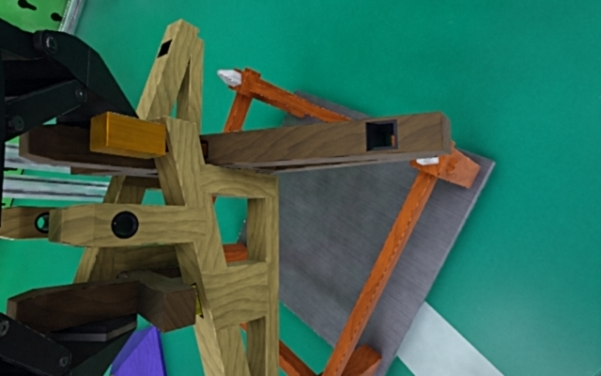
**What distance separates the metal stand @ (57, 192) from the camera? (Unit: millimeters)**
427 mm.

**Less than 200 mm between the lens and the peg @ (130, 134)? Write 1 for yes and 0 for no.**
1

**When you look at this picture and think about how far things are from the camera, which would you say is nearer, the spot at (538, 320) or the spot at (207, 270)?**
The spot at (207, 270).

